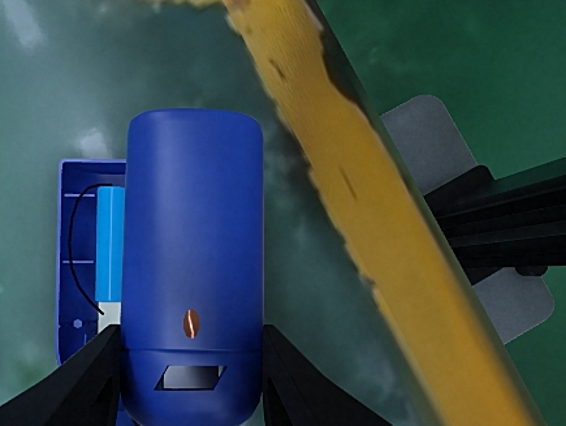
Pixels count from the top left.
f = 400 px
Find the depth of the surface at column 204, row 192. Roughly is fine. Answer in a sentence.
Answer: Looking through the camera, the surface at column 204, row 192 is about 11cm away.
depth from camera for the surface at column 129, row 364
Roughly is fine. Answer in a sentence.
Answer: The z-distance from the camera to the surface at column 129, row 364 is 10cm.
distance camera the surface at column 111, row 386
Roughly is fine. Answer in a sentence.
Answer: The camera is separated from the surface at column 111, row 386 by 9cm.
Tell me the distance between the camera and the surface at column 173, row 154. Roughly is fine. Answer in a sentence.
Answer: Looking through the camera, the surface at column 173, row 154 is about 11cm away.
Would you say the surface at column 116, row 245 lies more than 20cm from where the camera is? Reply YES or NO.
Answer: NO
Depth to the surface at column 150, row 145, please. Roughly is fine. Answer in a sentence.
Answer: From the viewpoint of this photo, the surface at column 150, row 145 is 11cm away.
Distance of the surface at column 476, row 183 relative to the surface at column 173, row 154? Roughly is fine. Answer in a sentence.
Answer: Measured point to point, the surface at column 173, row 154 and the surface at column 476, row 183 are 66cm apart.
